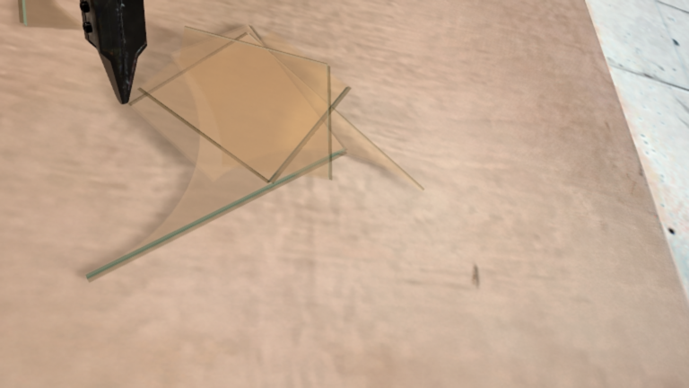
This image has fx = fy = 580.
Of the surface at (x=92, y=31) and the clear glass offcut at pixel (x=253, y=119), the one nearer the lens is the surface at (x=92, y=31).
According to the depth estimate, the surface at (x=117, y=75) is 11.7 inches from the camera.
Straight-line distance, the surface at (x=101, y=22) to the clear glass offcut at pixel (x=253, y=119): 5.2 inches.
